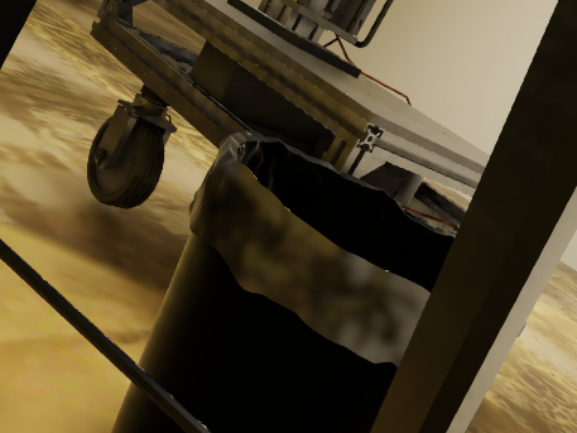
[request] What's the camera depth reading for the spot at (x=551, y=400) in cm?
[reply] 153.5 cm
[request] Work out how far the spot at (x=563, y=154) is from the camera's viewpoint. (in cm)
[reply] 25.2 cm
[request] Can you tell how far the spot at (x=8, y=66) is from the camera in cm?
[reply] 173.2 cm
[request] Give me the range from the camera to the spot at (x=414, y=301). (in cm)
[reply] 50.5 cm
